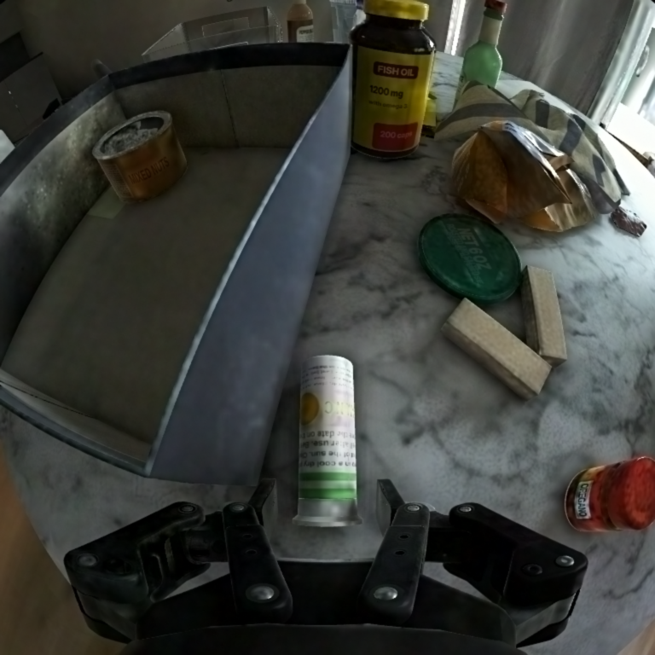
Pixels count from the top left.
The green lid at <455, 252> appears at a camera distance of 23.1 cm.
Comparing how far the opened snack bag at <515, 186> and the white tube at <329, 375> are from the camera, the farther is the opened snack bag.
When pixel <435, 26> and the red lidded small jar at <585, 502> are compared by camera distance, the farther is pixel <435, 26>.
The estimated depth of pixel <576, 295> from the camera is 22.2 cm.
